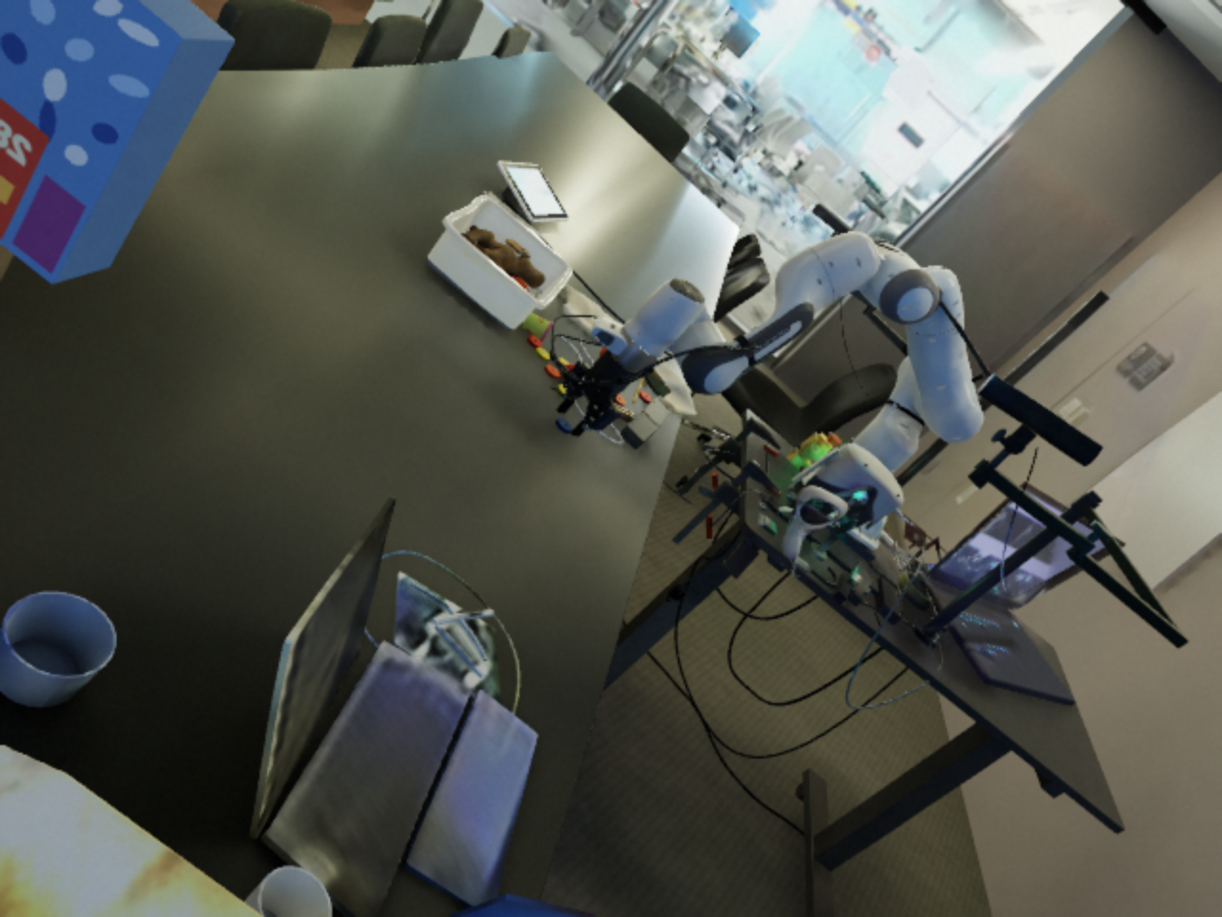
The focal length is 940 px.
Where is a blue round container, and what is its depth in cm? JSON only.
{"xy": [52, 650], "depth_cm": 82.9}
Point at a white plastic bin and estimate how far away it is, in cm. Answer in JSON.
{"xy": [453, 262], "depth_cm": 190.2}
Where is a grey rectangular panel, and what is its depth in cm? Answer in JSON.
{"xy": [335, 814], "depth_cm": 89.1}
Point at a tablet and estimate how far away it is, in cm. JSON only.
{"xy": [533, 199], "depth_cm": 255.2}
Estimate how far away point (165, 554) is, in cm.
98.6
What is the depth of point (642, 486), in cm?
187.2
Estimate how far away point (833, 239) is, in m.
1.71
